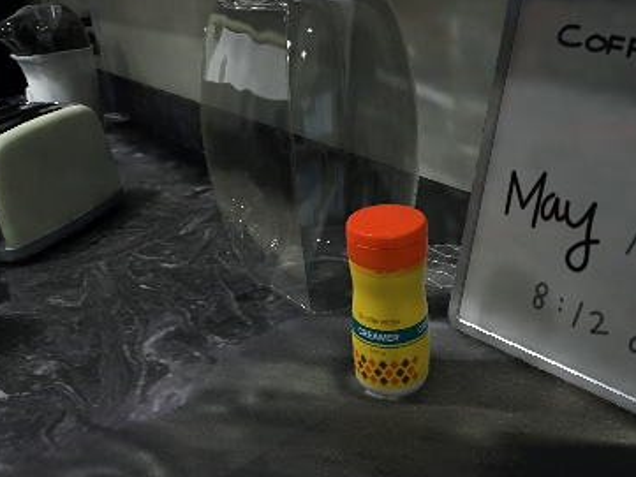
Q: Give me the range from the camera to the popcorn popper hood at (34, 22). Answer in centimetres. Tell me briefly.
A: 135.9 cm from the camera.
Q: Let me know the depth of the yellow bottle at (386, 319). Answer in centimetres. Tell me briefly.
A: The yellow bottle at (386, 319) sits about 53.8 cm away.
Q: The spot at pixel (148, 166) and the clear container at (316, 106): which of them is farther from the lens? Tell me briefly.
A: Farther: the spot at pixel (148, 166)
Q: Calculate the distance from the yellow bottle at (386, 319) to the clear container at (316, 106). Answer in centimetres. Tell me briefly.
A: Looks like 19.9 cm.
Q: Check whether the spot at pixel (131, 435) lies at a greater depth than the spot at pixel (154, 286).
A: No
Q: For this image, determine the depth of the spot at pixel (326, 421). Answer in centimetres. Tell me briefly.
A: Around 55.8 cm.
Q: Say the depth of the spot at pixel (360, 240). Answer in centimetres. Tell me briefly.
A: Depth: 51.4 cm.
